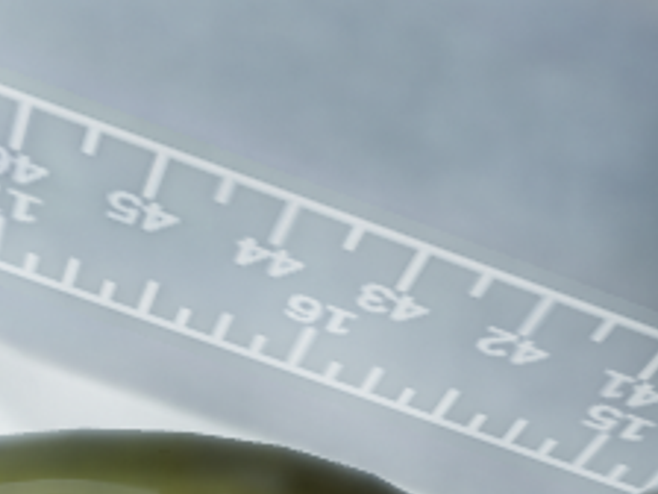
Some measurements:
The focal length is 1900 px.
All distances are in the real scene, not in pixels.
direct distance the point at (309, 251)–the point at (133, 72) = 2.1 cm
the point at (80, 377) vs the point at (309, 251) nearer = the point at (309, 251)
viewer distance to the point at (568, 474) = 16.2 cm
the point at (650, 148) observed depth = 12.4 cm
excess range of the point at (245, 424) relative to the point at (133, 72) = 3.7 cm
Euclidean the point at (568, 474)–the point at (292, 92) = 5.0 cm
